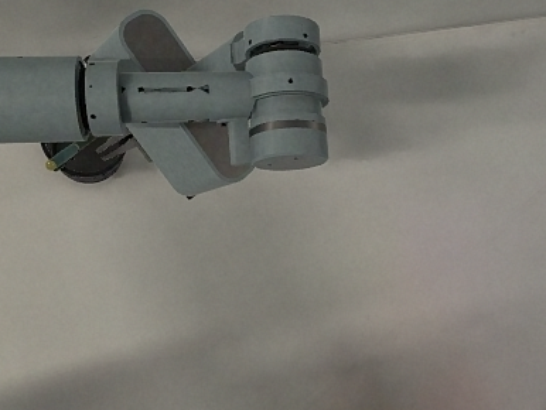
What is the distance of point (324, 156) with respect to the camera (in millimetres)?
417

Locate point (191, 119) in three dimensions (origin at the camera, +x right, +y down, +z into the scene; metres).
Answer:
(-0.051, -0.055, 0.424)

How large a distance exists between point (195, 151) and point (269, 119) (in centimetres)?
15.3

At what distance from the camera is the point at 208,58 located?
0.48 meters

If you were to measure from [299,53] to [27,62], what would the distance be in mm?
163

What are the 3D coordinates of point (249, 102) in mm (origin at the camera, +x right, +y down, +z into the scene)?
(-14, -65, 418)

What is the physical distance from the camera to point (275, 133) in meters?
0.41

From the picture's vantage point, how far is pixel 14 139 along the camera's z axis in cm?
40.9

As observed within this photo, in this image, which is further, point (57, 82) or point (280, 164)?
point (280, 164)

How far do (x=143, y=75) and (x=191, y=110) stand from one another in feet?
0.12

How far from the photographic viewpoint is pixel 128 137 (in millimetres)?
657

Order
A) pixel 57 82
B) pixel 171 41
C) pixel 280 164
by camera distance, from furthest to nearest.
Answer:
pixel 171 41
pixel 280 164
pixel 57 82

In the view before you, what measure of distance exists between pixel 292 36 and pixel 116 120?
0.12 metres

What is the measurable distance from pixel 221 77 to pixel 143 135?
19.1cm

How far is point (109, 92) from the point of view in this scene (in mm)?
400

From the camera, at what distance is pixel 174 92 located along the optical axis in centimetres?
41.2

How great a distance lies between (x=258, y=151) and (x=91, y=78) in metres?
0.11

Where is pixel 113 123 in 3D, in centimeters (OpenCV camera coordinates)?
(-9.7, -5.0, 40.9)

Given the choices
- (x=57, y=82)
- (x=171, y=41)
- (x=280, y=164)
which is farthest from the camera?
(x=171, y=41)

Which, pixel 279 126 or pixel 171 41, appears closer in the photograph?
pixel 279 126

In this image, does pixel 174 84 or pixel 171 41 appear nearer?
pixel 174 84

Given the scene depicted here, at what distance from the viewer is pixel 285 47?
1.369 ft

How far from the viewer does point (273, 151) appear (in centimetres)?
40.5
